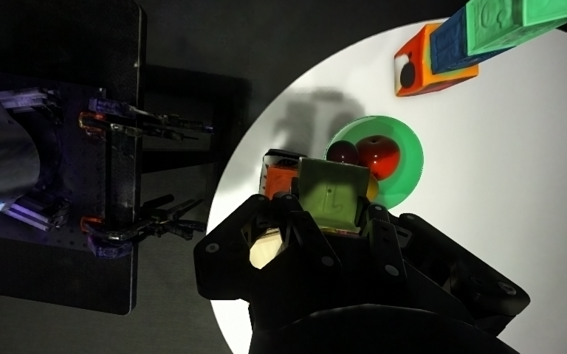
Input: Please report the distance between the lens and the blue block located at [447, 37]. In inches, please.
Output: approx. 9.0 inches
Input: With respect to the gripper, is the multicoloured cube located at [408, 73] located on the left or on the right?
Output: right
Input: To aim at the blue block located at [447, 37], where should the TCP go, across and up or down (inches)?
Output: right: 6.3 inches, up: 5.9 inches
